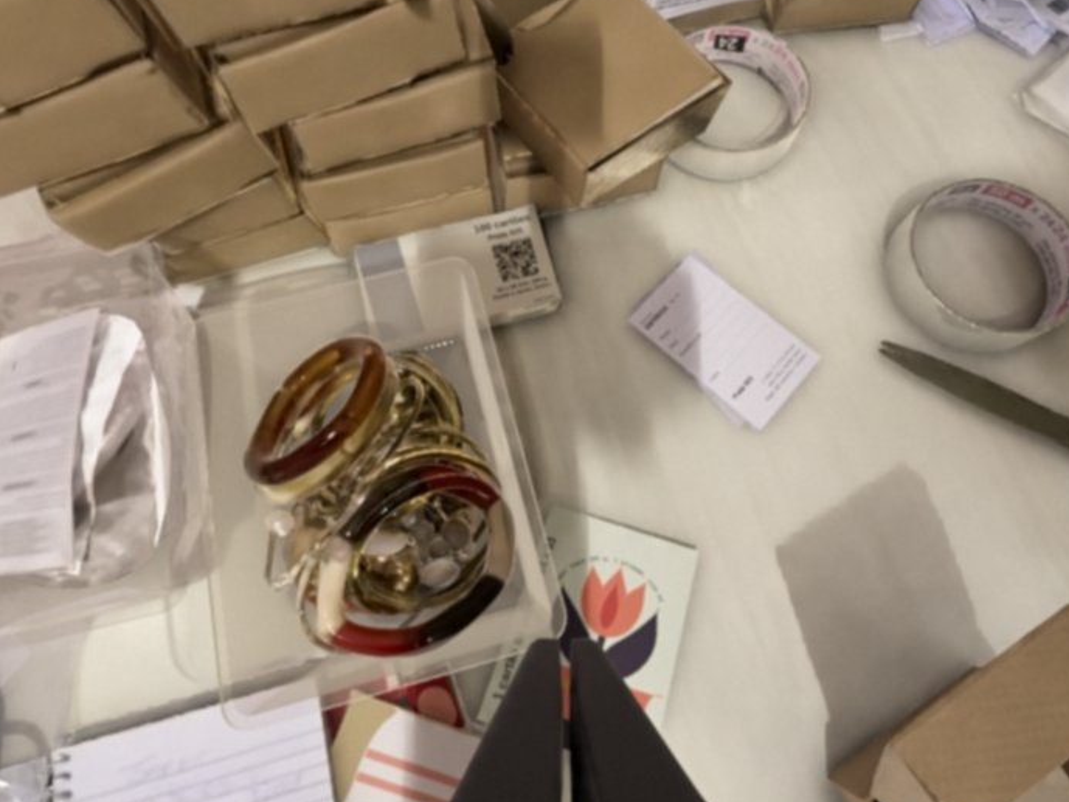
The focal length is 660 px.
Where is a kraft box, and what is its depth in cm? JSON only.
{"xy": [587, 55], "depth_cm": 29.0}
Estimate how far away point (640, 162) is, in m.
0.302
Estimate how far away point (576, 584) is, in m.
0.280
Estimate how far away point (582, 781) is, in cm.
5.7
